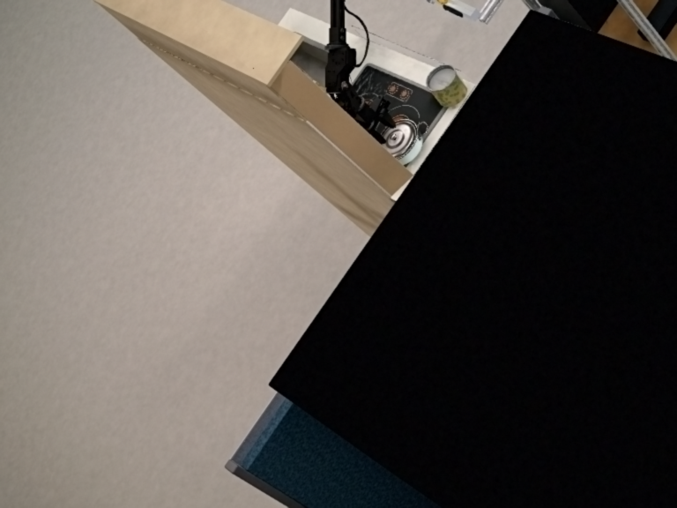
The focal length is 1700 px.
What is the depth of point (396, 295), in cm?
293.8
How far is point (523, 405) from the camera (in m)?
2.871
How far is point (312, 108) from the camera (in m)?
3.159
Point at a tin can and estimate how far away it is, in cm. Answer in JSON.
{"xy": [447, 90], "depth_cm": 335.2}
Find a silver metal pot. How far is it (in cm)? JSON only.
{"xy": [417, 145], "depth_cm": 336.9}
